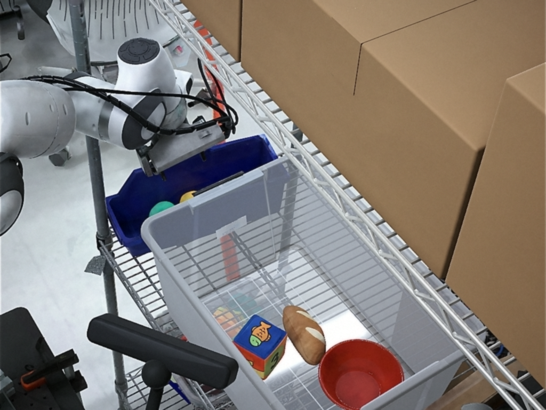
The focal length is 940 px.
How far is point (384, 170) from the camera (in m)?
0.940
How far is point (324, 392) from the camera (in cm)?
171.3
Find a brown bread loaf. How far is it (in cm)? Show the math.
Position in the image: (313, 352)
Opposite edges: (291, 342), (318, 324)
Size in pixels = sqrt((318 - 291)^2 + (342 - 324)^2) = 32 px
Real size ≈ 6.2 cm
Distance = focal length * real size / size in pixels = 940 * 6.2 / 32 = 182.1 cm
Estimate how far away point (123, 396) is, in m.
2.405
